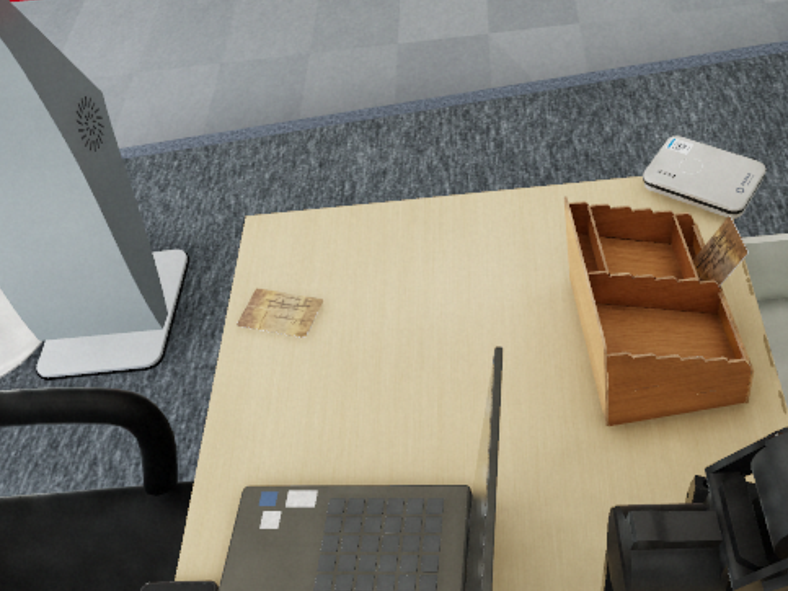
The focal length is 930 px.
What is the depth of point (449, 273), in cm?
105.4
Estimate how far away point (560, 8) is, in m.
2.587
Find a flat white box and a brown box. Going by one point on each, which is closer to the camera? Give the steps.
Flat white box: at (674, 164), depth ≈ 110.1 cm
Brown box: at (656, 306), depth ≈ 92.7 cm
Depths: 92.7 < 110.1
Closer to the camera: brown box
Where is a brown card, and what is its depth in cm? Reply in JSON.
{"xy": [270, 312], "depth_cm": 104.1}
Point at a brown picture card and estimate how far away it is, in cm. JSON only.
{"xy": [710, 265], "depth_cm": 94.3}
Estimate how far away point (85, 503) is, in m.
1.179
